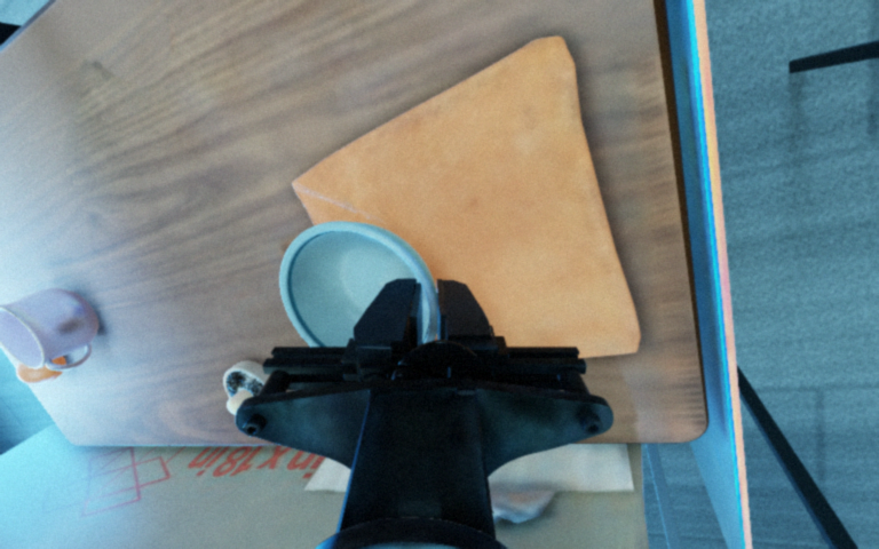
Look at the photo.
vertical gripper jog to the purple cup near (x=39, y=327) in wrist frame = down 79 millimetres
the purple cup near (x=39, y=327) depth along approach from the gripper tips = 108 millimetres
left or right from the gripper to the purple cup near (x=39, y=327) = left
